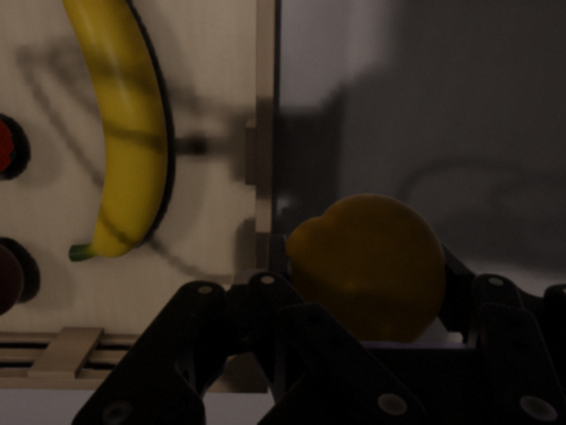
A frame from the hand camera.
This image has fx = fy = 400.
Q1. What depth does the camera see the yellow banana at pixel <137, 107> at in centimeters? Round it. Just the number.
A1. 21

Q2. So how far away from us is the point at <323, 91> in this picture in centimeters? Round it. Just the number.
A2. 25

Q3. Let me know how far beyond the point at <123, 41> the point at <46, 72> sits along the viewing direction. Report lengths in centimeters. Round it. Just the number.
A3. 3

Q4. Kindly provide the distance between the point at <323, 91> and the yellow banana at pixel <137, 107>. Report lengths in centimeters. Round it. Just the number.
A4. 11

